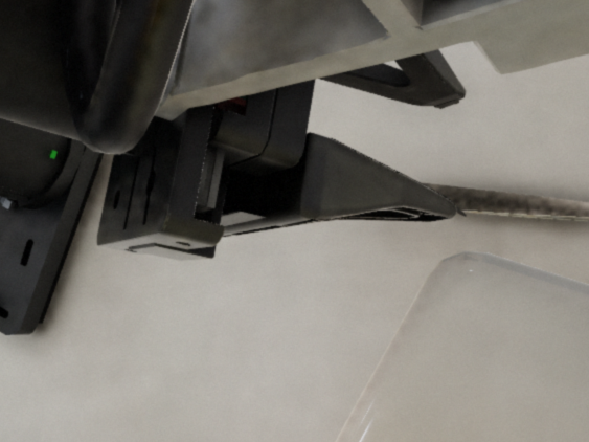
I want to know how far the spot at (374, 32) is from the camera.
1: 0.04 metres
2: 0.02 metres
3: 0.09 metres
3
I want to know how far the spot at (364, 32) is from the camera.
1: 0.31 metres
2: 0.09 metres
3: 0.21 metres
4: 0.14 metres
2
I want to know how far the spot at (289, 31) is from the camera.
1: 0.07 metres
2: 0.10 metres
2
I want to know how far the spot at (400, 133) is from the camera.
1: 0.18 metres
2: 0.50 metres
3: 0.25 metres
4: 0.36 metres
3
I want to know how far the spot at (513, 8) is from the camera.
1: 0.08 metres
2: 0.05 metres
1
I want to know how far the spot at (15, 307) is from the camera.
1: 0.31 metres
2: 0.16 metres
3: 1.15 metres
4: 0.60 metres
1
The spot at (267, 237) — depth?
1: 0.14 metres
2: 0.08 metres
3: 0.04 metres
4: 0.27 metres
4
